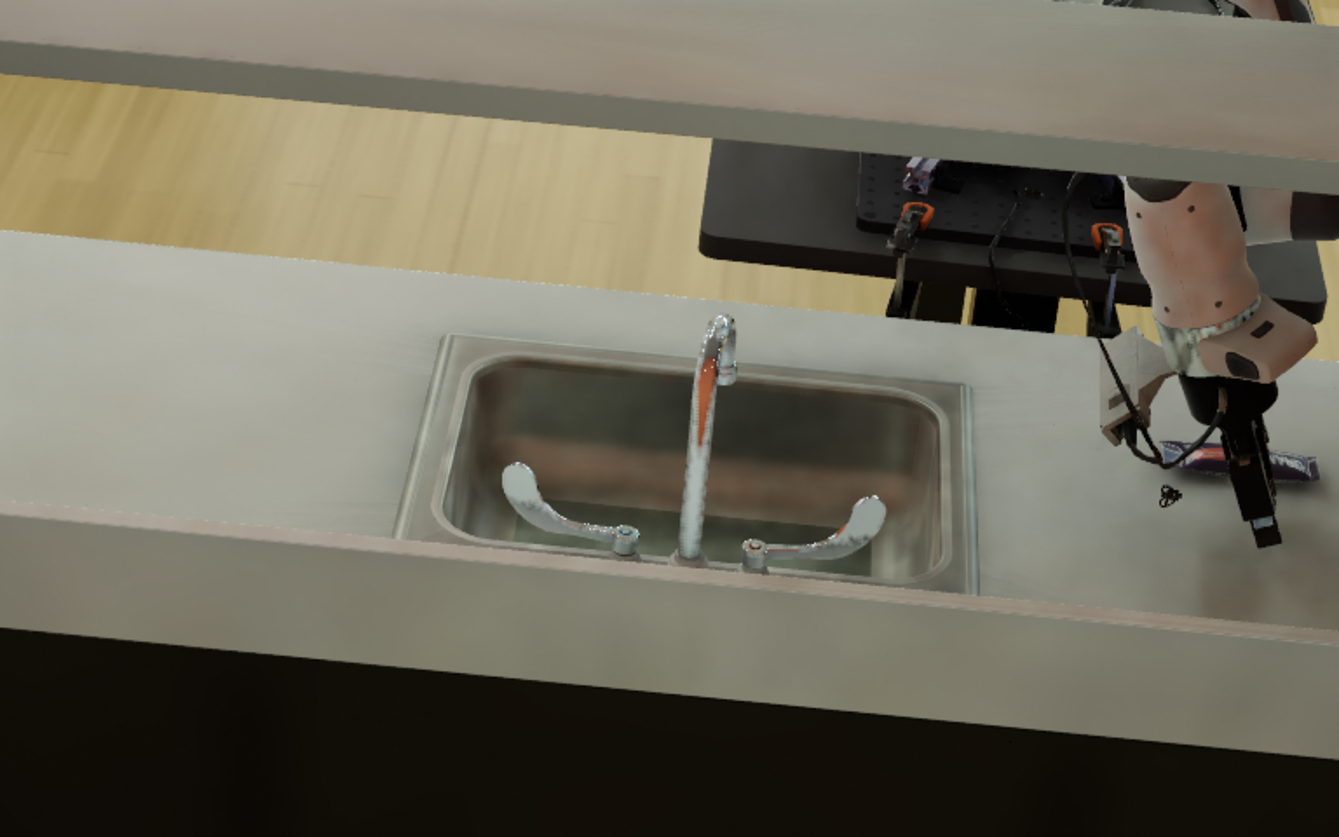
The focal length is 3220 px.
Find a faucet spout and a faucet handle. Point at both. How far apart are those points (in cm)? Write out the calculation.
Faucet spout: pixel (701, 417), depth: about 246.3 cm
Faucet handle: pixel (534, 503), depth: about 254.3 cm
Difference in the image plane: about 14.8 cm
Depth difference = 254.3 - 246.3 = 8.0 cm
Straight-line distance = sqrt(difference in the image plane^2 + depth difference^2) = sqrt(14.8^2 + 8.0^2) = 16.8 cm
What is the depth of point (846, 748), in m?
2.493
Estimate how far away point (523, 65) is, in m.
2.243
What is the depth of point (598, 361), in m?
2.885
